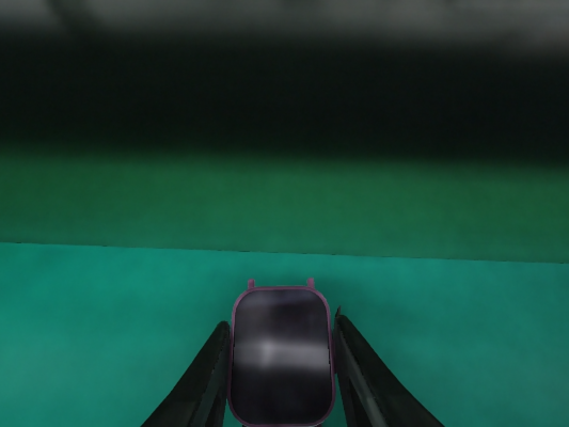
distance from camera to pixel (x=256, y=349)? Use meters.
0.086 m

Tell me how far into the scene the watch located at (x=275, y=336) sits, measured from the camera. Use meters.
0.087 m

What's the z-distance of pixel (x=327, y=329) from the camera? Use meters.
0.088 m

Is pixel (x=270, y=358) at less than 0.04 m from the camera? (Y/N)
N

